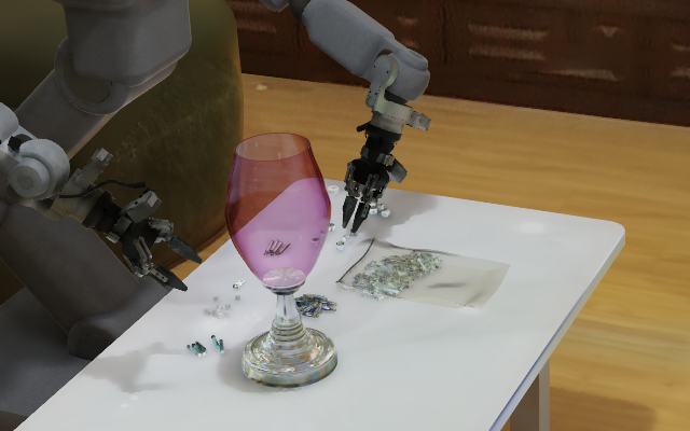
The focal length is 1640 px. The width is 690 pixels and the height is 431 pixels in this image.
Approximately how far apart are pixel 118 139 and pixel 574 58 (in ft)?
4.969

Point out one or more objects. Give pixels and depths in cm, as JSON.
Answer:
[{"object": "pink glass vessel", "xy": [270, 197], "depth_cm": 250.6}]

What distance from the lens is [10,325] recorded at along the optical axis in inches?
129.52

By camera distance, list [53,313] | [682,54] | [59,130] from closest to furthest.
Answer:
[59,130] < [53,313] < [682,54]

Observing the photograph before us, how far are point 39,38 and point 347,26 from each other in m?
1.053

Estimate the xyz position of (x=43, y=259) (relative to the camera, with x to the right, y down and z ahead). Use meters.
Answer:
(-0.572, 0.083, 3.122)

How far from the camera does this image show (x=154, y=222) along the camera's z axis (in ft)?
8.711

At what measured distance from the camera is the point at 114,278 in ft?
10.461

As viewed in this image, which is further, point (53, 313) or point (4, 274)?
point (4, 274)

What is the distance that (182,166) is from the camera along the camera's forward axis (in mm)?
3943

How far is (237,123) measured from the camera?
13.481 ft

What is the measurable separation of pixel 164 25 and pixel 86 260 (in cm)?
54.7

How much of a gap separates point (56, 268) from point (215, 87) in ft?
3.194

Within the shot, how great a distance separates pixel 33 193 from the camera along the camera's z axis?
8.423 feet

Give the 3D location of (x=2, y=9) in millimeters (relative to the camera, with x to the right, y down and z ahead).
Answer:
(-831, -501, 3991)

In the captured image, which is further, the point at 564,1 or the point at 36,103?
the point at 564,1

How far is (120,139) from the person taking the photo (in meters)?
3.847

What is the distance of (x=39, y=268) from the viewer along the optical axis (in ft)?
10.262
